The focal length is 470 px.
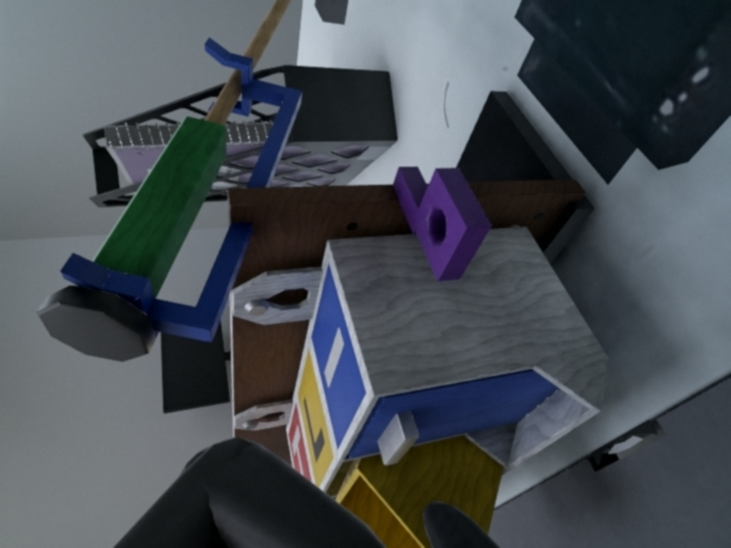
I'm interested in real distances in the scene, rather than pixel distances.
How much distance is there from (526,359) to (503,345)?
0.010 m

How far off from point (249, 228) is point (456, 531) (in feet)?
0.428

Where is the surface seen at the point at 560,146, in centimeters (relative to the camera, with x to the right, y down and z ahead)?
(11.0, -7.2, 26.4)

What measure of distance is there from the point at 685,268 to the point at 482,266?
0.085m

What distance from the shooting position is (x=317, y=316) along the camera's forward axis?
240mm

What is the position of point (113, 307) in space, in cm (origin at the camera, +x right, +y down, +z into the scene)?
(-7.8, 1.0, 14.5)

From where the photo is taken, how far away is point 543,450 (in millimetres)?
302

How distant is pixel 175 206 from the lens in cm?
18.2

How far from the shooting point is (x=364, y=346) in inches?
7.00

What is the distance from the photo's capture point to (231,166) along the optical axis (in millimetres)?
485

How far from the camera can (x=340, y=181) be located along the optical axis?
0.611m

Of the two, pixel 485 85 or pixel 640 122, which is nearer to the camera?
pixel 640 122

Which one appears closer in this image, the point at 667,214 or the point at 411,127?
the point at 667,214

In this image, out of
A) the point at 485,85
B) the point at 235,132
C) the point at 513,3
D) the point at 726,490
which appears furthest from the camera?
the point at 235,132

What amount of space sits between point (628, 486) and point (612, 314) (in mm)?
89

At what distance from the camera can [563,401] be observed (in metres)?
0.213

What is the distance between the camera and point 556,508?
295 mm
